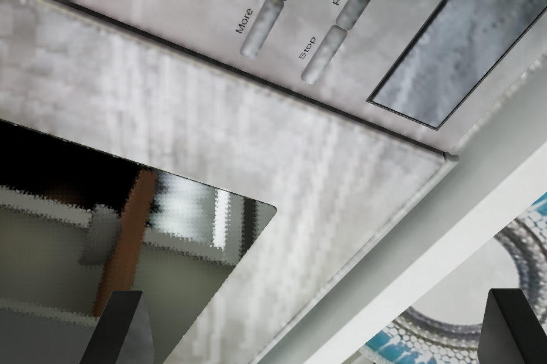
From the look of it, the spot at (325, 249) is 25.4 cm from the camera.
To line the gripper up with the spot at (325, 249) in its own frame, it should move 0.7 cm right and 5.4 cm down.
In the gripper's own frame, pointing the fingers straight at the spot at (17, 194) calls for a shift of 11.2 cm left and 1.7 cm down.
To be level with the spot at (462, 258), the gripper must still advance 8.8 cm.
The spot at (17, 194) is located 13.9 cm from the end effector's fingertips.
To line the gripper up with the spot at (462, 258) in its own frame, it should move 6.6 cm right and 5.3 cm down.
